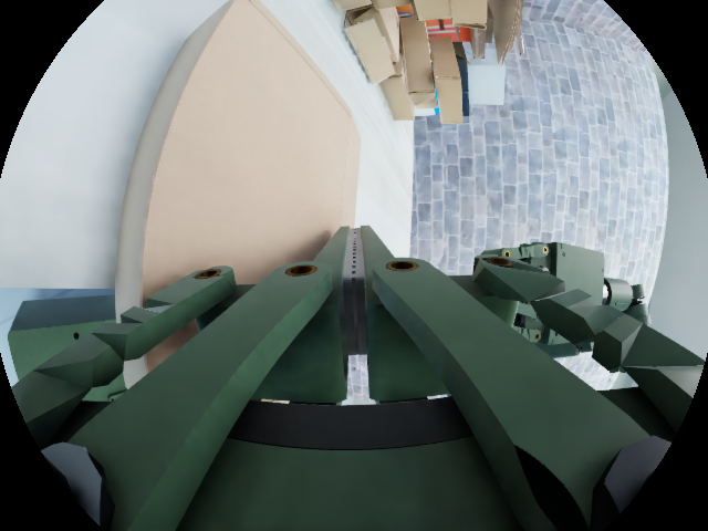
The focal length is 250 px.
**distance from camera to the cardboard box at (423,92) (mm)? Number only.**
305

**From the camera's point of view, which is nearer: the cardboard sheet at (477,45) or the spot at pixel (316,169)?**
spot at pixel (316,169)

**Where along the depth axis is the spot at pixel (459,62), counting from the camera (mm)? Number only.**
364

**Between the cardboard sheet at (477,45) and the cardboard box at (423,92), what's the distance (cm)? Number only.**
18

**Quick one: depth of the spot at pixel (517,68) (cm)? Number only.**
62

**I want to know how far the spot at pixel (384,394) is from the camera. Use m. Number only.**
0.05

